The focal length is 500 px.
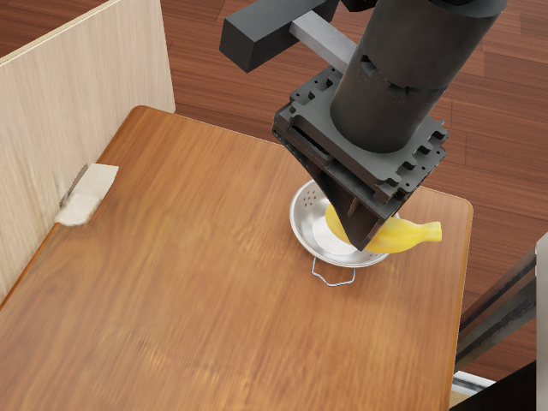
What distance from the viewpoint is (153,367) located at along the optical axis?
39.3 cm

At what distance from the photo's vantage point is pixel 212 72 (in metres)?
1.459

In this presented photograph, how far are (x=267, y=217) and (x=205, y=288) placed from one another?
91 millimetres

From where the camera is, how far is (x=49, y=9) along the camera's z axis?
156.4 centimetres

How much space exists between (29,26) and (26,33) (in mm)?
36

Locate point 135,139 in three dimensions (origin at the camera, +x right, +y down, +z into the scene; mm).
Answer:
(-142, -68, 516)

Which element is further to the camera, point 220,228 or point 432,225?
point 220,228

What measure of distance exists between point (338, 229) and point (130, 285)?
7.22 inches

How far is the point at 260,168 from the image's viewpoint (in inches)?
19.90

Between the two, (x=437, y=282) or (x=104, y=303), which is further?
(x=437, y=282)

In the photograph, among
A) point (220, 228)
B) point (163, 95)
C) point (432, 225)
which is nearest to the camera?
point (432, 225)

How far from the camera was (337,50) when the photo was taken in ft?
1.006

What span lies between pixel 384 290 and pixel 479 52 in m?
1.385

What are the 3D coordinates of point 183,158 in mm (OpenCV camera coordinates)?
(-91, -47, 506)

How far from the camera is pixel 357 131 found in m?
0.302

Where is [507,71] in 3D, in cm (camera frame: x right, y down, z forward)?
(71.8, -41.3, 154.2)

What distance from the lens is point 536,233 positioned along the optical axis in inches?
48.27

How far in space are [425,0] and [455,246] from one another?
0.964 feet

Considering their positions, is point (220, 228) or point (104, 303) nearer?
point (104, 303)

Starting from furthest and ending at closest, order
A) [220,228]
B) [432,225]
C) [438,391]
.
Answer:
[220,228], [438,391], [432,225]

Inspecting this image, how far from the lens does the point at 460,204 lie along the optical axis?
0.497 meters

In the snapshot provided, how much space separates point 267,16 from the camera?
30.8 cm

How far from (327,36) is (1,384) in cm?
34.6
